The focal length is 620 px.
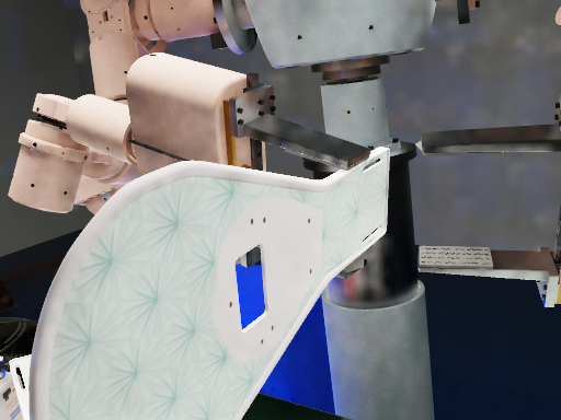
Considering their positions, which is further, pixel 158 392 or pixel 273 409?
pixel 273 409

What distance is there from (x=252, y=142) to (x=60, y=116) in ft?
0.703

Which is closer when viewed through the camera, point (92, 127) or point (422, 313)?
point (92, 127)

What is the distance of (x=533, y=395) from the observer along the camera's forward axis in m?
2.124

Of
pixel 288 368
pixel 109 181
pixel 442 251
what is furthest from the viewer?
pixel 288 368

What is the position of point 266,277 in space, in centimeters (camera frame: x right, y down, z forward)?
(-0.8, 3.7, 34.5)

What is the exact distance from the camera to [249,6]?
93.7 cm

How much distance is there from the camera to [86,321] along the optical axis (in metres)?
0.254

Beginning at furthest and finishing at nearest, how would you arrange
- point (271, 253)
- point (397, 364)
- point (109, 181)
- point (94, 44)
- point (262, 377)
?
point (397, 364) → point (94, 44) → point (109, 181) → point (262, 377) → point (271, 253)

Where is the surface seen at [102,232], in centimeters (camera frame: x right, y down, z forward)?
(-7.0, 0.9, 24.5)

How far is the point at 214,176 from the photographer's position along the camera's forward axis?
0.941ft

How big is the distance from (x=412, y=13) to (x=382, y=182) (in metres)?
0.527

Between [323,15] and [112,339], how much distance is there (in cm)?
71.7

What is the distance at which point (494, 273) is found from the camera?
432 mm

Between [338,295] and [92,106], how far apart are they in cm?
59.9

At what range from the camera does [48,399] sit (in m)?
0.250

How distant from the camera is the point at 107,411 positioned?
0.914ft

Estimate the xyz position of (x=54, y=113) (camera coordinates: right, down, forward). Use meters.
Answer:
(-0.206, -0.088, 0.568)

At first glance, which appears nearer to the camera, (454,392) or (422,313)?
(422,313)

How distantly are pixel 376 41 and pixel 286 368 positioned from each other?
751 millimetres

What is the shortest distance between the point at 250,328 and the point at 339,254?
0.280 ft

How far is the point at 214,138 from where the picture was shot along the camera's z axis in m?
0.427

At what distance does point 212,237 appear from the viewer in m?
0.299
